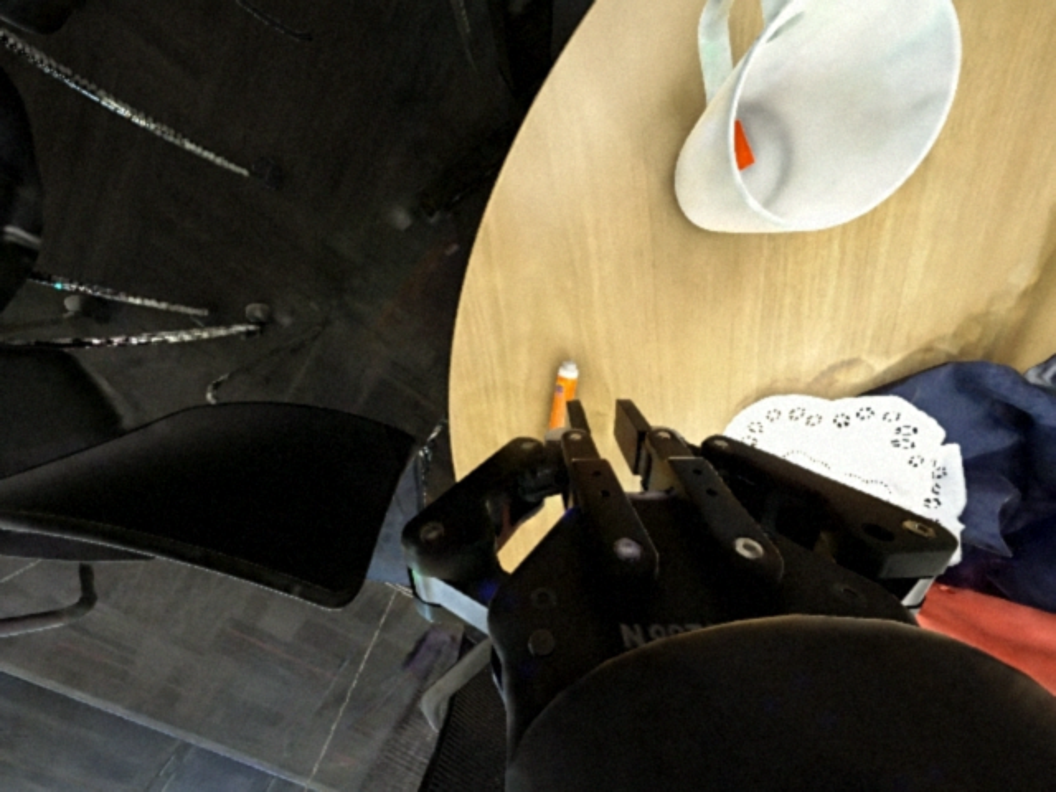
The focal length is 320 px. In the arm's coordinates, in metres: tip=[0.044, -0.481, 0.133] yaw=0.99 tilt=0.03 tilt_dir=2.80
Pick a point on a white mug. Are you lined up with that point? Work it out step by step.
White mug: at (848, 61)
Going straight down, the gripper lands at: (575, 367)
Offset right in the image ≈ 0.127 m
Offset up in the image ≈ 0.169 m
Image right, in the arm's axes = (cos(yaw), sin(yaw)) = (cos(0.99), sin(0.99)) = (0.549, 0.836)
Image up, in the arm's axes = (-sin(yaw), cos(yaw)) = (-0.836, 0.549)
Move = offset right · image right + offset up · image up = 0.127 · (0.549, 0.836) + 0.169 · (-0.836, 0.549) = (-0.072, 0.199) m
New position = tip + move = (0.044, -0.481) + (-0.072, 0.199) = (-0.028, -0.282) m
Length of the move = √((-0.072)² + 0.199²) = 0.212 m
Lined up (within 0.02 m)? 0.212 ≥ 0.02, so no
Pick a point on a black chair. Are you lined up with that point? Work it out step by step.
Black chair: at (306, 489)
Going straight down, the gripper lands at: (575, 367)
Offset right in the image ≈ -0.301 m
Offset up in the image ≈ -0.154 m
Image right, in the arm's axes = (cos(yaw), sin(yaw)) = (cos(0.99), sin(0.99)) = (0.549, 0.836)
Image up, in the arm's axes = (-sin(yaw), cos(yaw)) = (-0.836, 0.549)
Move = offset right · image right + offset up · image up = -0.301 · (0.549, 0.836) + (-0.154) · (-0.836, 0.549) = (-0.037, -0.336) m
New position = tip + move = (0.044, -0.481) + (-0.037, -0.336) = (0.007, -0.817) m
Length of the move = √((-0.037)² + (-0.336)²) = 0.338 m
Lined up (within 0.02 m)? 0.338 ≥ 0.02, so no
